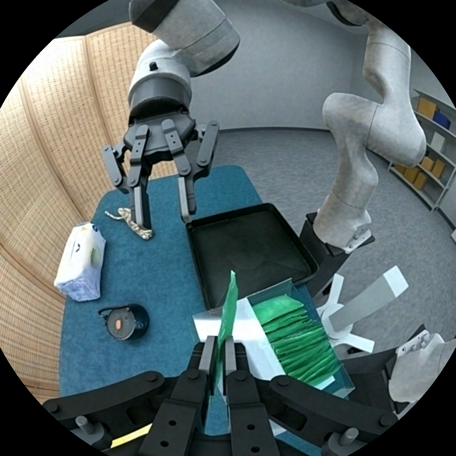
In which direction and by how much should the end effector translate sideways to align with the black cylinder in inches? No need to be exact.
That's 8 inches left.
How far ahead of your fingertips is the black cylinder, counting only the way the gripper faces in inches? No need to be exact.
About 8 inches.
